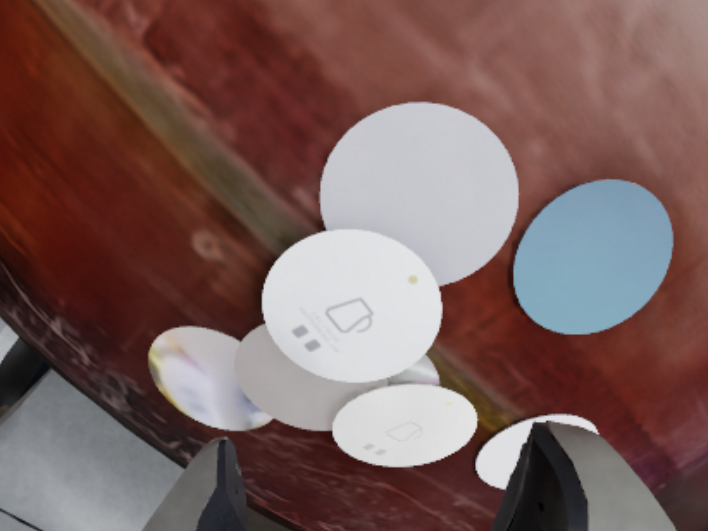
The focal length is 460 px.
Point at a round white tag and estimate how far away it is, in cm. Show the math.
Position in the image: (312, 293)
Opposite edges: (262, 306), (442, 306)
Span in the image = 442 − 262 = 180 px
True span ≈ 5.2 cm
Depth = focal length × true span / span in the image = 460 × 5.2 / 180 = 13.3 cm
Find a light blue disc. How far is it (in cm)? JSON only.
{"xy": [602, 223], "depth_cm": 11.8}
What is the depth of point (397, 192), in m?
0.117
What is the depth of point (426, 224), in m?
0.121
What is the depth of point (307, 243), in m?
0.121
